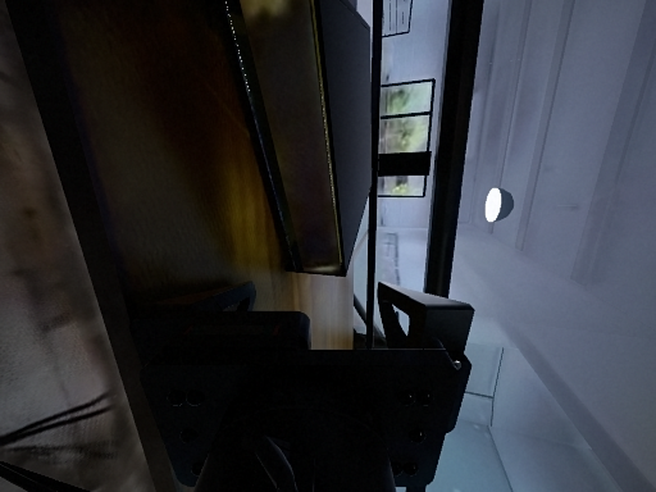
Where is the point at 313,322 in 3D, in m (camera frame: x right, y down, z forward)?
(-0.023, 0.116, 0.356)

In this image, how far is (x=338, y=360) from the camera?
7.4 centimetres

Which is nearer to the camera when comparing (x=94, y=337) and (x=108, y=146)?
(x=108, y=146)

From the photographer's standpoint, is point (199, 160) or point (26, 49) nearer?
point (26, 49)

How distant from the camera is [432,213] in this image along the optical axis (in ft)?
2.164

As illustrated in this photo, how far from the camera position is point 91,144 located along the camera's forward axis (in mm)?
88

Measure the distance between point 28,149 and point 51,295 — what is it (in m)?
0.362

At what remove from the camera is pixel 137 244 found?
0.346ft

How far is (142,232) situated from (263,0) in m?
0.130

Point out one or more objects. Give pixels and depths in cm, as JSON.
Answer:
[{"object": "black box", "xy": [328, 196], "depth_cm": 17.5}]

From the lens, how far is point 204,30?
0.439ft

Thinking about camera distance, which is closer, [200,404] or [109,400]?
[200,404]

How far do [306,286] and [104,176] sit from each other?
25.0 centimetres

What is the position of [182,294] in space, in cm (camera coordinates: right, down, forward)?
(-8.1, 2.7, 13.0)

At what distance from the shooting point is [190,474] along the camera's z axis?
9.1cm

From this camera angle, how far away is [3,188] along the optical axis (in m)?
0.521

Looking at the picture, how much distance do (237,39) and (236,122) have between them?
0.149 feet

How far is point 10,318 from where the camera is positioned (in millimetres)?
542
